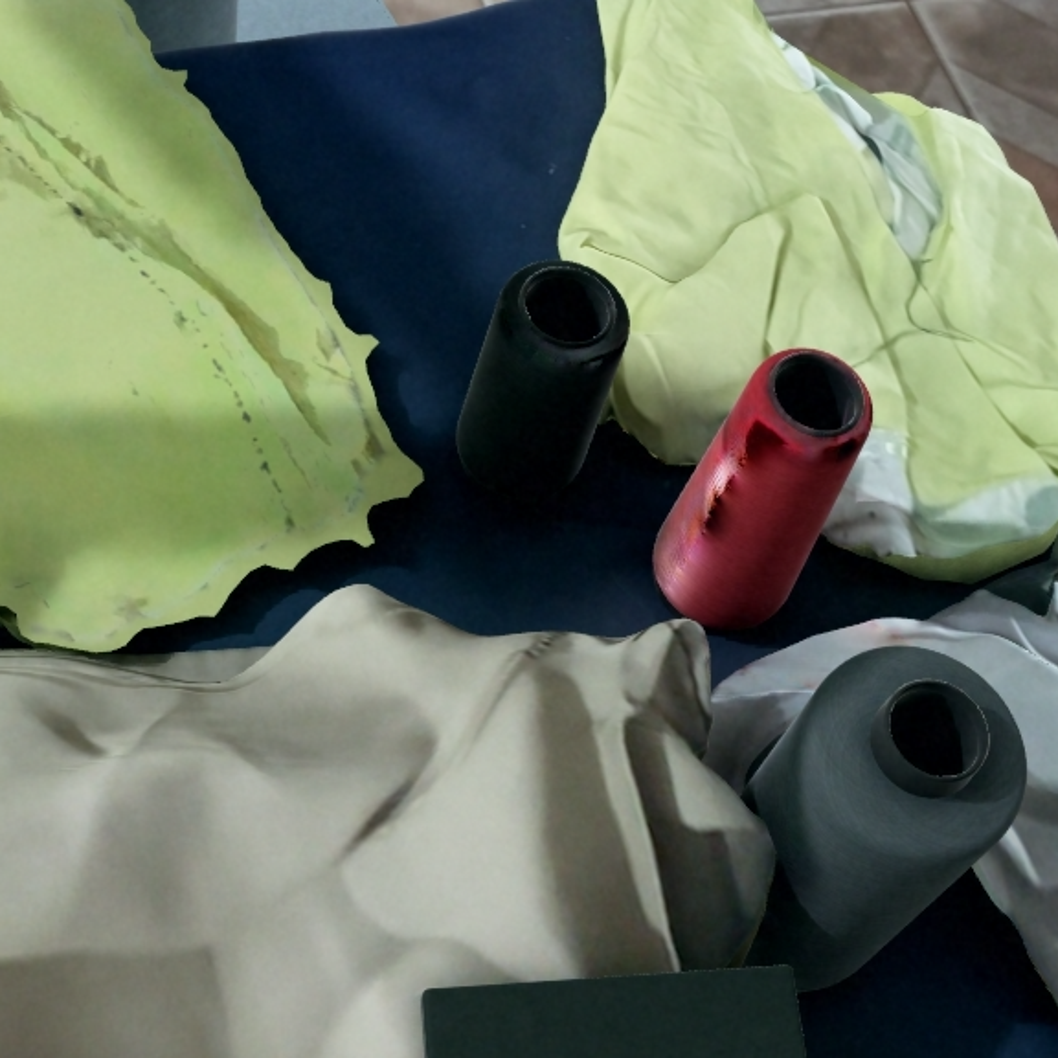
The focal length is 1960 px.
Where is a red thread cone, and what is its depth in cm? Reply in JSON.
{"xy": [785, 476], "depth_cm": 67.8}
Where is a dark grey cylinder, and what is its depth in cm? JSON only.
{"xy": [952, 772], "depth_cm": 62.6}
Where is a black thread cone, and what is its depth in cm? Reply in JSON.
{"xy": [528, 357], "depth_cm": 67.7}
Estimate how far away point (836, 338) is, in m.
0.839
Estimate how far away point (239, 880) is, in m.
0.595
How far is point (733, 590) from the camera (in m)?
0.740
